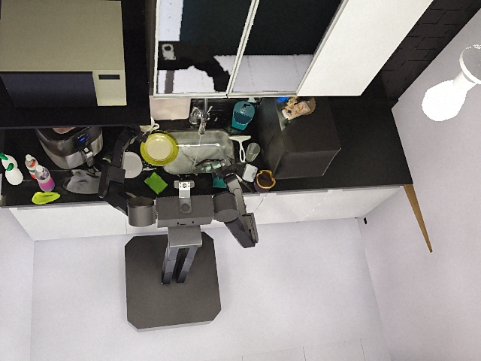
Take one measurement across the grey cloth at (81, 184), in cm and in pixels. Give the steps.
Physical span ~ 13.3 cm
Endpoints: (80, 193), (83, 170)
Span in pixels = sqrt((83 - 80)**2 + (193 - 170)**2) = 23 px
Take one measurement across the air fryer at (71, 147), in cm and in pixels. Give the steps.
Physical span ~ 30.6 cm
Endpoints: (43, 148), (102, 147)
Span in pixels = sqrt((102 - 43)**2 + (148 - 147)**2) = 59 px
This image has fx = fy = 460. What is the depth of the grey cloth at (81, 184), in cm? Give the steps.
Depth = focal length * physical span / span in pixels = 460 * 13.3 / 23 = 266.0 cm
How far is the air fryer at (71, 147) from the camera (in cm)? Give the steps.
Depth = focal length * physical span / span in pixels = 460 * 30.6 / 59 = 238.6 cm
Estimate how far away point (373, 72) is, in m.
2.13
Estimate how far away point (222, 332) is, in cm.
321.3
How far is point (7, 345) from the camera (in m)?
2.92
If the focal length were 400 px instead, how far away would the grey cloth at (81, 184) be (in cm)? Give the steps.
Depth = focal length * physical span / span in pixels = 400 * 13.3 / 23 = 231.3 cm
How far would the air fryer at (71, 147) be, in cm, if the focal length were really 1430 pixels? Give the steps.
Depth = focal length * physical span / span in pixels = 1430 * 30.6 / 59 = 741.7 cm
